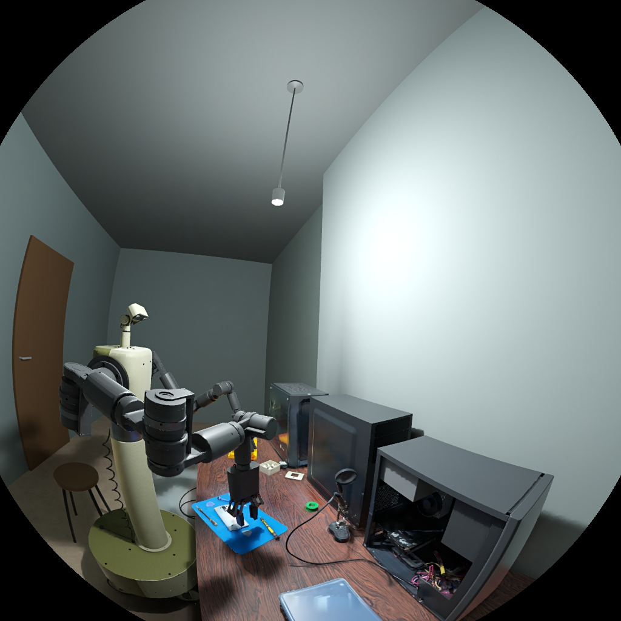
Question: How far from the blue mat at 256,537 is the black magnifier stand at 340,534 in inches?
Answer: 10.1 inches

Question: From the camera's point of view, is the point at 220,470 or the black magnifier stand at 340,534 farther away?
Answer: the point at 220,470

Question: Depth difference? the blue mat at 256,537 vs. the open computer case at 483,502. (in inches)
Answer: 10.4 inches

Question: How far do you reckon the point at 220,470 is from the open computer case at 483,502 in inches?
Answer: 41.5 inches

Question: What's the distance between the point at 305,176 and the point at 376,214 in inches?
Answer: 40.3 inches

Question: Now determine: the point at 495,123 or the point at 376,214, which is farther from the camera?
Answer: the point at 376,214

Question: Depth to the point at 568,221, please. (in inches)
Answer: 11.6 inches

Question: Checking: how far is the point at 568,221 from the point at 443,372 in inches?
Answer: 22.0 inches

